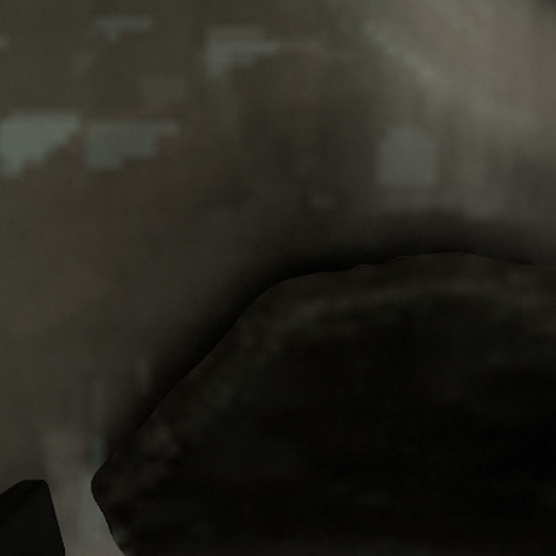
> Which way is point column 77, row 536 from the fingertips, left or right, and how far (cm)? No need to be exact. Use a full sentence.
To line the gripper up with point column 77, row 536, it needs to move 5 cm left.
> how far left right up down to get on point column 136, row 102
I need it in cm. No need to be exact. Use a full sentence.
Centering the claw on point column 136, row 102 means moving it 3 cm left and 5 cm up.
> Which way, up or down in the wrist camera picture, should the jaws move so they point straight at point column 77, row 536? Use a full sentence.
To face point column 77, row 536 head-on, the arm should shift in its camera frame down.
